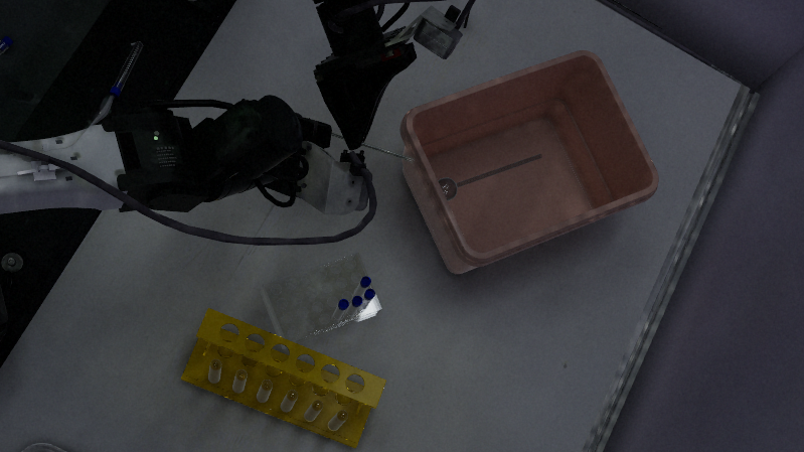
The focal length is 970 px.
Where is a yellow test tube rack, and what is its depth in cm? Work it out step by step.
Position in the image: (255, 362)
Edges: (196, 344), (369, 414)
Apparent span = sqrt((369 - 196)^2 + (414 - 344)^2) = 187 px
Real span: about 23.5 cm
Distance from the camera = focal length * real span / apparent span = 970 * 23.5 / 187 = 121.9 cm
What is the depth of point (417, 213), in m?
1.323
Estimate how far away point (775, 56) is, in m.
1.450
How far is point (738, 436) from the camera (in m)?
0.987
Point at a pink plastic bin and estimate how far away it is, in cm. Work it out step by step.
Position in the image: (575, 149)
Edges: (415, 200), (628, 114)
Apparent span = sqrt((628 - 415)^2 + (200 - 114)^2) = 230 px
Real span: about 29.5 cm
Distance from the camera = focal length * real span / apparent span = 970 * 29.5 / 230 = 124.4 cm
